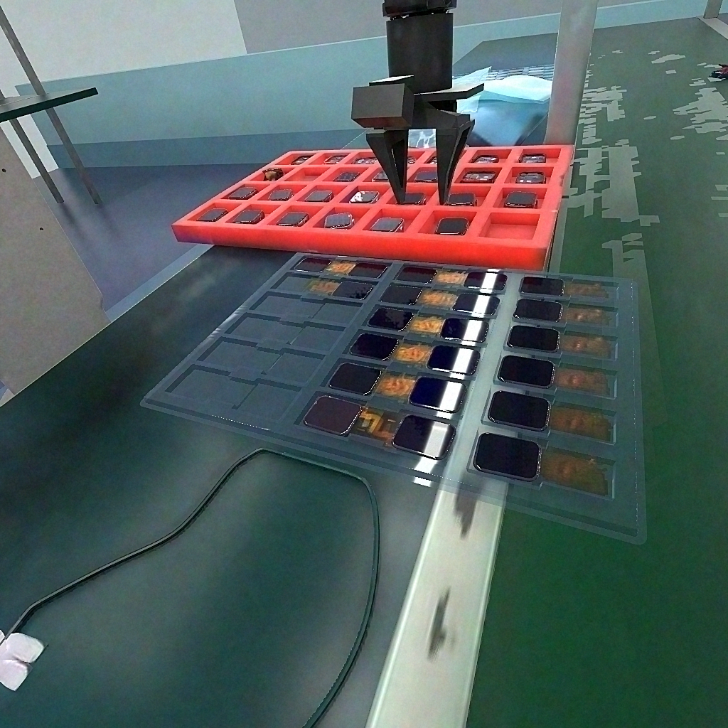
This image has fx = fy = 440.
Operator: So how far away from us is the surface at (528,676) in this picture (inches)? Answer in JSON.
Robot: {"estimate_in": 8.0}
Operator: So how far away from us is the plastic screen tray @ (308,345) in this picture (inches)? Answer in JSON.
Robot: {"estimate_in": 16.2}
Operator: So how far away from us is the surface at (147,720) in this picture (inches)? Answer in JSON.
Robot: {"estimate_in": 8.2}
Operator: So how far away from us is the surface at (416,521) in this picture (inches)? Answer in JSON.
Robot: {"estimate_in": 10.5}
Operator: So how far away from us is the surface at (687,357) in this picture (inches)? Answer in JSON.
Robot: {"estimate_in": 13.5}
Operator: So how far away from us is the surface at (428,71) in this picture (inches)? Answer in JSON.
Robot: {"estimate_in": 14.7}
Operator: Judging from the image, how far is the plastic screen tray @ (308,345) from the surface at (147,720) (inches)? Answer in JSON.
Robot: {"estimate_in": 11.1}
